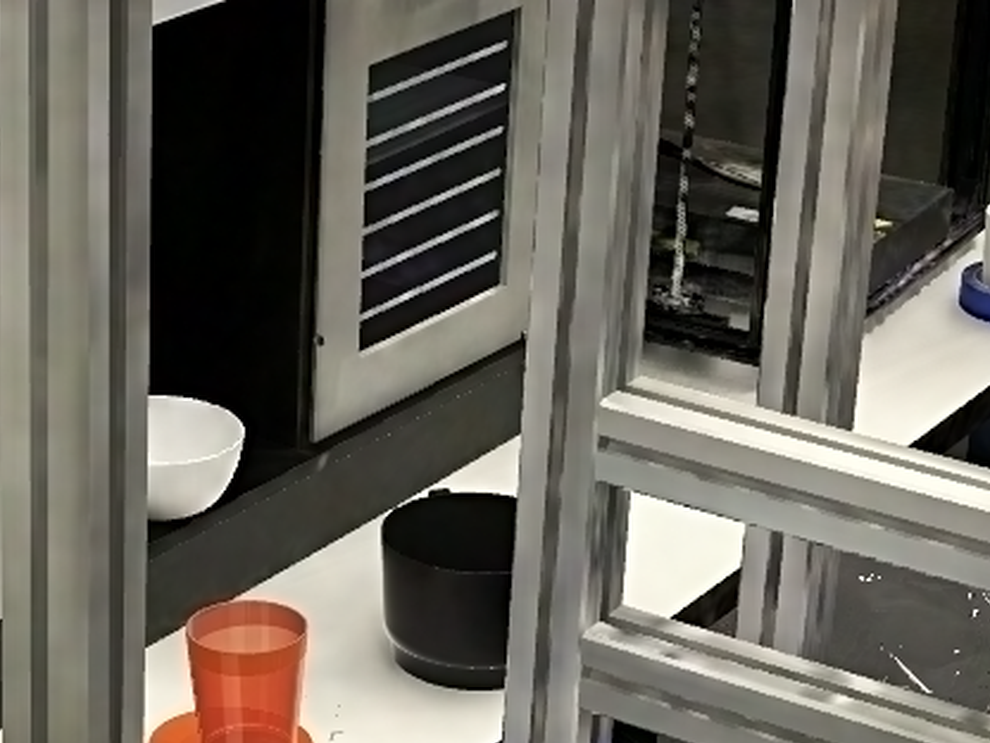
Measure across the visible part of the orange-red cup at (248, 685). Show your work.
Physical size ≈ 6.6 cm
Edges: (193, 685), (302, 685)
Size in the image = 302 − 193 = 109 px
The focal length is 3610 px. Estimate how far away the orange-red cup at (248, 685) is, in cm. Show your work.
Distance from the camera = focal length × physical size / size in the image = 3610 × 6.6 / 109 = 218.6 cm
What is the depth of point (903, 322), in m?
2.947
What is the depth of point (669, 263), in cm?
296.8
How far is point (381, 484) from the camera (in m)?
2.553
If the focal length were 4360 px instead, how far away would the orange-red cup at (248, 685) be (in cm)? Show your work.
Distance from the camera = focal length × physical size / size in the image = 4360 × 6.6 / 109 = 264.0 cm
